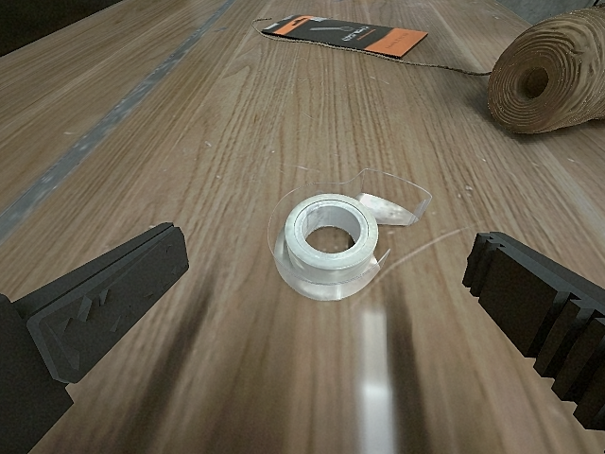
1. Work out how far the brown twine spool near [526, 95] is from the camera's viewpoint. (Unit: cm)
Roughly 16.5 cm
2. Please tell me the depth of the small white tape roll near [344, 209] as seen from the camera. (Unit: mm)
Roughly 120 mm
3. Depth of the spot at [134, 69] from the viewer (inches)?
Roughly 11.5 in
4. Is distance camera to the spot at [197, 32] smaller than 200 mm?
No
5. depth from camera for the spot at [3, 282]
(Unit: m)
Roughly 0.129 m
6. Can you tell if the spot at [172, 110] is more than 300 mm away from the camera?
No
